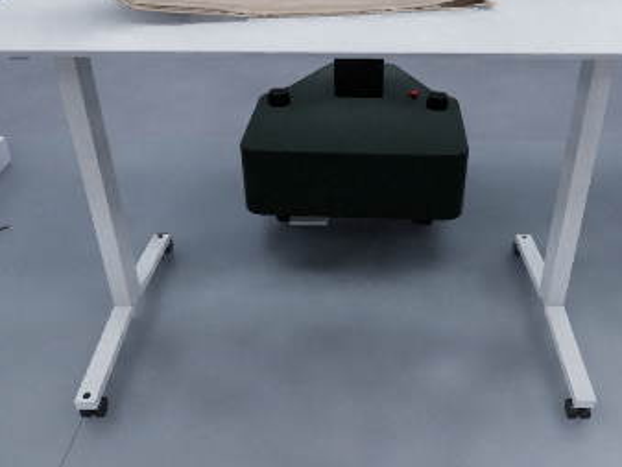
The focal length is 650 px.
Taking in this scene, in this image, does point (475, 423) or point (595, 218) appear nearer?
point (475, 423)

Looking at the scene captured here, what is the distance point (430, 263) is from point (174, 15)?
3.320 ft

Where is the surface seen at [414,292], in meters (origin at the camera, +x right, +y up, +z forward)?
(0.272, -0.154, 1.701)

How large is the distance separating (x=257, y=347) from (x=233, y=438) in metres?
0.254

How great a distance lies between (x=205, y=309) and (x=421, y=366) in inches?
22.08

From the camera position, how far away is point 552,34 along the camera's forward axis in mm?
963

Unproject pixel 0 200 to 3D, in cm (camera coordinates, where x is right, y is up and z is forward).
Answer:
(-97.0, 10.7, 214.4)

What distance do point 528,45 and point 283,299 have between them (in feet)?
3.197

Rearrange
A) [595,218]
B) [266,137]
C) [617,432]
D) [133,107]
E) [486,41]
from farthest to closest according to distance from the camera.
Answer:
[133,107], [595,218], [266,137], [617,432], [486,41]

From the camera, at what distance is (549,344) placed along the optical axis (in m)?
1.527

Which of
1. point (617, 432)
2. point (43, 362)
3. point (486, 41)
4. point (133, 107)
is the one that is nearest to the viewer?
point (486, 41)

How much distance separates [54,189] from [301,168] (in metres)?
0.940

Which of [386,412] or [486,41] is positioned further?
[386,412]

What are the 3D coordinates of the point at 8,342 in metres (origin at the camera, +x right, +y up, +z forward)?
(-0.704, -0.253, 1.611)

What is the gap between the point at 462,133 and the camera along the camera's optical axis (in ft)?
5.707

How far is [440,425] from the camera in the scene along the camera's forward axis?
1352 mm

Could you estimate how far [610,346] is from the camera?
4.962 ft

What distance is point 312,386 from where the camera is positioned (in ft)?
4.771

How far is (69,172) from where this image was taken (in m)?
2.281

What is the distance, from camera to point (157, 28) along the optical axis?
102.2 centimetres

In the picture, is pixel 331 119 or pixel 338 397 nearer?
pixel 338 397

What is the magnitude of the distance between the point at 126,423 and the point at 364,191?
790mm

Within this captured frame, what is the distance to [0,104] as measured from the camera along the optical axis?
2772mm
